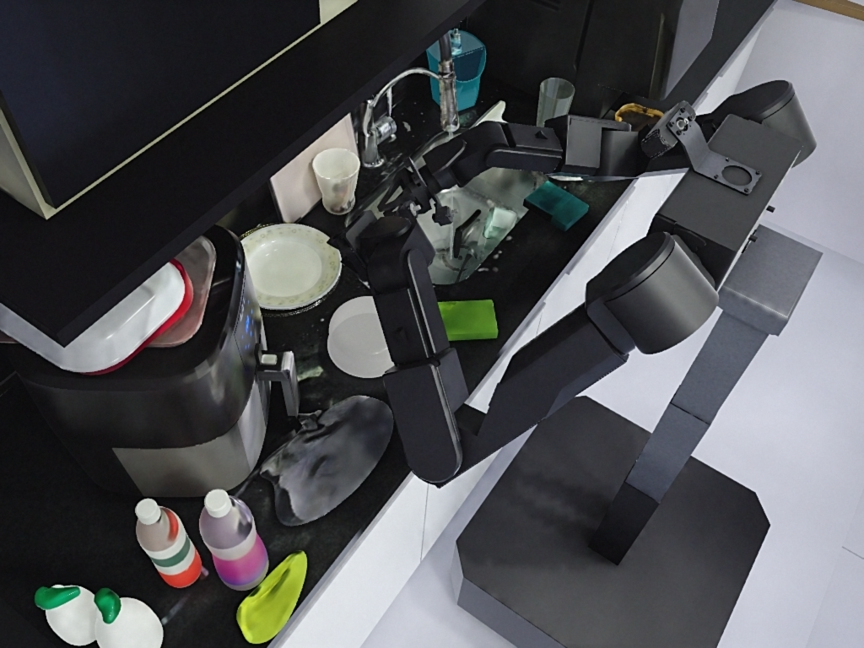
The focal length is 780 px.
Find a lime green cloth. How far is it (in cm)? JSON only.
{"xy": [266, 619], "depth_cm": 110.6}
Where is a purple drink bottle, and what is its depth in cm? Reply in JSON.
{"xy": [250, 564], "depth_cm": 108.3}
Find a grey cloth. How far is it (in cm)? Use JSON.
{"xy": [353, 424], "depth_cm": 128.0}
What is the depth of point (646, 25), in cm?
157.2
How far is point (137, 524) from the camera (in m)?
1.00
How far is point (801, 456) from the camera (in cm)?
229.1
